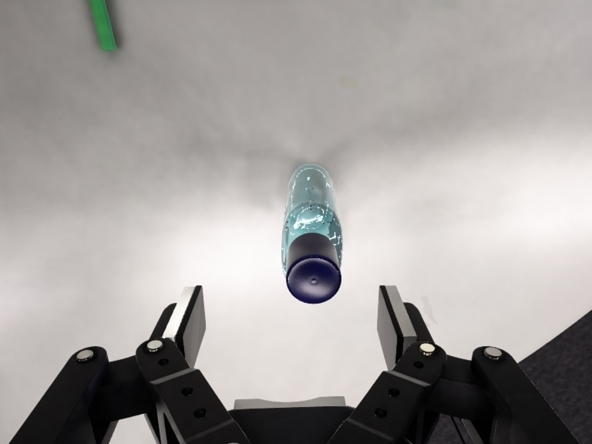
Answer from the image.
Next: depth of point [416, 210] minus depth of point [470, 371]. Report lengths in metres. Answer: 0.165 metres
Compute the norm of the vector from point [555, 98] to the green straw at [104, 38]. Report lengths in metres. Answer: 0.271 metres
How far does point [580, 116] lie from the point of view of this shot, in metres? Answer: 0.287 metres
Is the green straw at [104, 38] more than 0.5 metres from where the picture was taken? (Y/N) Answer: N
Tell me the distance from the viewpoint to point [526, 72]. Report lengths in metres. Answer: 0.278 metres
